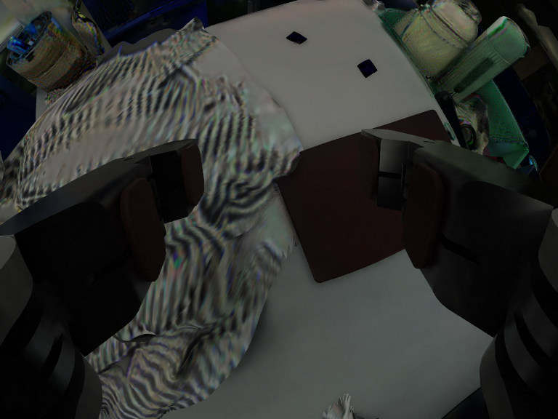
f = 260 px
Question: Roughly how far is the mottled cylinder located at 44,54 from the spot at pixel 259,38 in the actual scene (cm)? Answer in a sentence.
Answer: The straight-line distance between the mottled cylinder located at 44,54 and the spot at pixel 259,38 is 32.2 cm.

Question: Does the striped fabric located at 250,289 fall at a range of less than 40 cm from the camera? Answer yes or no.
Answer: yes

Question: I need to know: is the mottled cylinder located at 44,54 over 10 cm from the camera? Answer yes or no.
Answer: yes

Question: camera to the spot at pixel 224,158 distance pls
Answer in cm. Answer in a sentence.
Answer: Along the camera's viewing axis, the spot at pixel 224,158 is 26.1 cm out.

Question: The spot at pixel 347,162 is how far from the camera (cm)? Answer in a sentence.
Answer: Measured from the camera, the spot at pixel 347,162 is 27.3 cm away.

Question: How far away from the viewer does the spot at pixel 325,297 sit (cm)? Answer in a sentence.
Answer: The estimated depth of the spot at pixel 325,297 from the camera is 26.3 cm.

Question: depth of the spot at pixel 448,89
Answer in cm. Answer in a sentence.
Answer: The distance between the camera and the spot at pixel 448,89 comes out to 41.6 cm.

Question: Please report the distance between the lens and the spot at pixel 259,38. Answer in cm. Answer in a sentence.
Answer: The spot at pixel 259,38 is at a depth of 29.0 cm.

